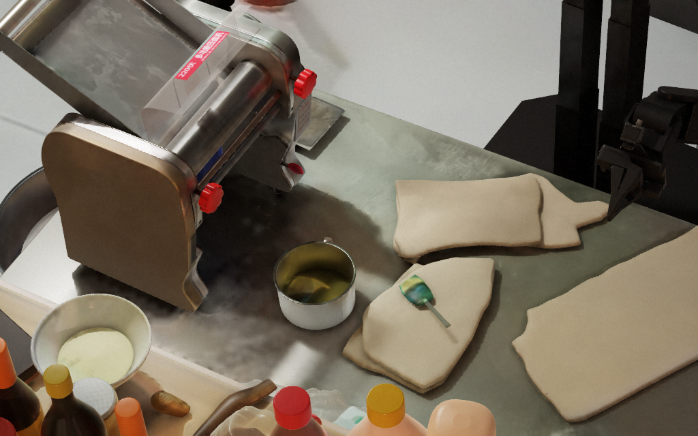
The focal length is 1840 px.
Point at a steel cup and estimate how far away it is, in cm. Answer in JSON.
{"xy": [320, 285], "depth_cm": 301.7}
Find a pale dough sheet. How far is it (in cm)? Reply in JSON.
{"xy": [445, 204], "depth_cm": 310.3}
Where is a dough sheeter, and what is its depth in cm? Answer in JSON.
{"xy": [189, 80], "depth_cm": 272.9}
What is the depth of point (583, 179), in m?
3.680
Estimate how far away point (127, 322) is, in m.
2.558
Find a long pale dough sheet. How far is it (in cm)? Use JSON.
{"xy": [585, 371], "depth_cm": 287.8}
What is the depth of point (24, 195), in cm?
374.9
